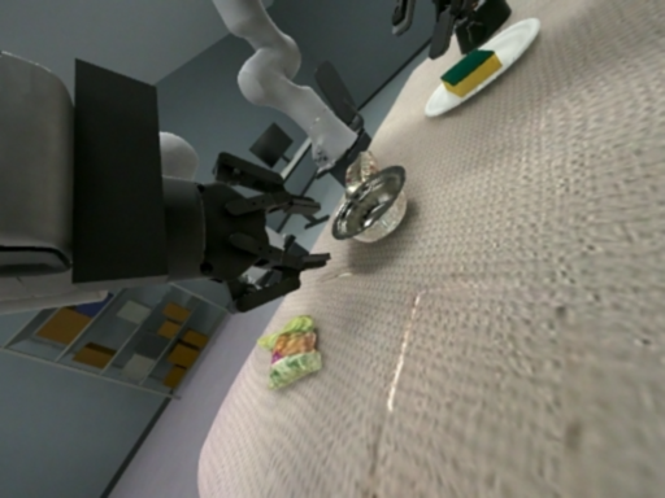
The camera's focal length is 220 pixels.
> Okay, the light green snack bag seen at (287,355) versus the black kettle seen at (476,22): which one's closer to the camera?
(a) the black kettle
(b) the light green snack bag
b
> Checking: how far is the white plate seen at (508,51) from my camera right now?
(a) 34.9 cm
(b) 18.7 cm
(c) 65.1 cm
a
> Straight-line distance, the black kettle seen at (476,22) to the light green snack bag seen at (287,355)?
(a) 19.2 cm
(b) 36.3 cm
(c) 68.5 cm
c
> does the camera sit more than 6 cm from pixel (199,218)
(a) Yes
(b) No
a
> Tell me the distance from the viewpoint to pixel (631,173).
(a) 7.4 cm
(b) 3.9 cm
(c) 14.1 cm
c
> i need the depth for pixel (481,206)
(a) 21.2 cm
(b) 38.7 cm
a
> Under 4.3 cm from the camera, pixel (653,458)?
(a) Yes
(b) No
b
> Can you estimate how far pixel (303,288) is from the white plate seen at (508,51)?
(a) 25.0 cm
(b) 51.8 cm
b
